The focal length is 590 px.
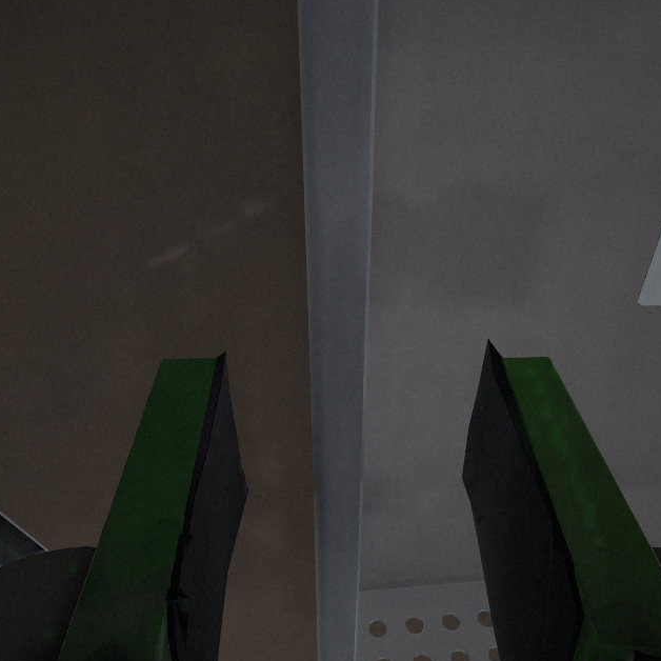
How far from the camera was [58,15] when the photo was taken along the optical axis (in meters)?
0.103

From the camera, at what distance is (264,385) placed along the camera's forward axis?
152 millimetres

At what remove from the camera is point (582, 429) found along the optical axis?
0.060 m

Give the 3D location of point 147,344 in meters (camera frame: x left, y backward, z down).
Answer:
(0.044, -0.142, 0.003)

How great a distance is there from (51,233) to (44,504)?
3.36 inches

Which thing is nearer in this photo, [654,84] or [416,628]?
[654,84]

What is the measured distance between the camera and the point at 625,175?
128 millimetres

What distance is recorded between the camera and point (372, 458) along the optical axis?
6.59 inches

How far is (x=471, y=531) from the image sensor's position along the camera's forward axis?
0.190 meters

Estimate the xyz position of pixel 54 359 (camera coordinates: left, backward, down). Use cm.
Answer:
(6.6, -14.2, 0.7)

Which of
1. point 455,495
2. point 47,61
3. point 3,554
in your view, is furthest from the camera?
point 3,554

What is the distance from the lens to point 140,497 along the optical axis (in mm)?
54

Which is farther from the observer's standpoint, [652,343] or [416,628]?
[416,628]

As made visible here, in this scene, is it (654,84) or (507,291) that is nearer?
(654,84)

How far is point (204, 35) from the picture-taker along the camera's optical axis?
107 millimetres

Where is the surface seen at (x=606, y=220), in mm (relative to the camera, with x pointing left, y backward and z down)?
(-63, -134, -25)

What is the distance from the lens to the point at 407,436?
16.4 centimetres

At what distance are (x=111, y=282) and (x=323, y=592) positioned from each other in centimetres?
8.7

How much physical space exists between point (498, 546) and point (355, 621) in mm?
25

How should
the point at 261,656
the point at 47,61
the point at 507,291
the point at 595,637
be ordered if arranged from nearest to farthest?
1. the point at 595,637
2. the point at 47,61
3. the point at 507,291
4. the point at 261,656

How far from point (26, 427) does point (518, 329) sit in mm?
128

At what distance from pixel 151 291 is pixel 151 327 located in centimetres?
1.0
